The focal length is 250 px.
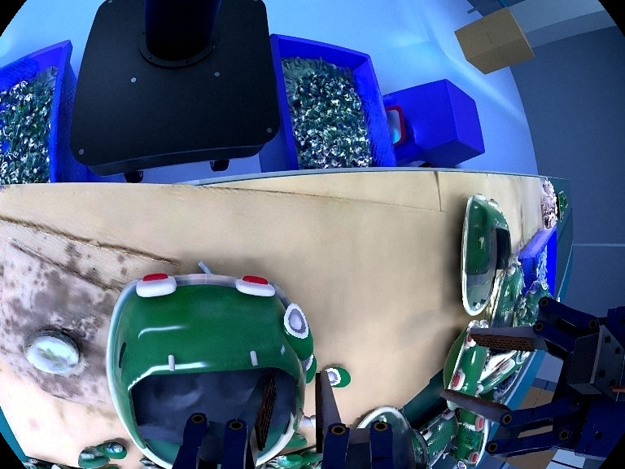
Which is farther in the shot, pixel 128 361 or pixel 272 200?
pixel 272 200

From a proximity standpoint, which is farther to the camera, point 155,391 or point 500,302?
point 500,302

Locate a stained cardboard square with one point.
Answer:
(119,268)

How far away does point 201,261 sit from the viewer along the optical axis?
0.545 ft

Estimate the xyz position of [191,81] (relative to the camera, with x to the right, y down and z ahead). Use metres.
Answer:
(-0.268, -0.340, 0.450)

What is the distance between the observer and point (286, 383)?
0.556 ft

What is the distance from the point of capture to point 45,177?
0.383 meters

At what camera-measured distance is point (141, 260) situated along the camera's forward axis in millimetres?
145

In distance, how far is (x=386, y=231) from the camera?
0.254 metres

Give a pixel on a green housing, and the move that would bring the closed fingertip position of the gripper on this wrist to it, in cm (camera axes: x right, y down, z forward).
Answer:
(476, 273), offset (22.4, -4.8, 13.7)

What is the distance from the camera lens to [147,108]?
0.408 meters

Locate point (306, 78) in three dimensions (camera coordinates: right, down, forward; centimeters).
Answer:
(-2.1, -52.8, 75.3)

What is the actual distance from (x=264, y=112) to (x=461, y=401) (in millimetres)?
607

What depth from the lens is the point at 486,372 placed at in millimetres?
262

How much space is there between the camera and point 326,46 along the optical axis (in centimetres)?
70.2

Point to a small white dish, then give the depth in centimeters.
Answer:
(60, 353), 10.2 centimeters

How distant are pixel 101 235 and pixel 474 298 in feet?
1.433

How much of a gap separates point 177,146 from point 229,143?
112 mm

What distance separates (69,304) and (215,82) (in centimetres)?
53.6

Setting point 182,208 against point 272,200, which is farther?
point 272,200
